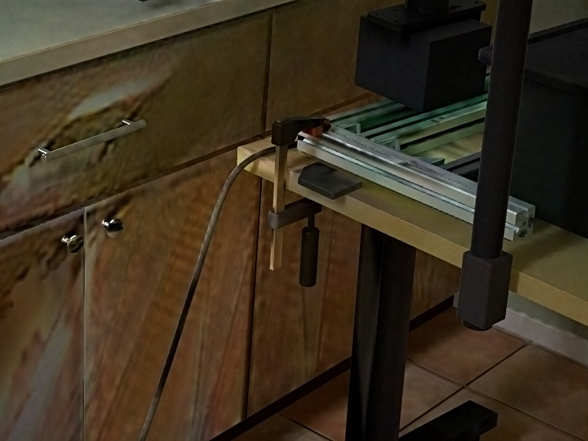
I'd like the distance from the camera to the point at 332,379.
A) 1.91m
B) 4.57m
C) 2.95m
D) 7.06m
C
Could you figure out which of the point at 504,439 and the point at 536,280 is farther away?
A) the point at 536,280
B) the point at 504,439
B
Camera-to-point at 351,260 range?
A) 0.63m
B) 5.57m
C) 1.30m
D) 2.69m
D
distance camera the point at 390,315
A) 1.13m
B) 2.33m
B
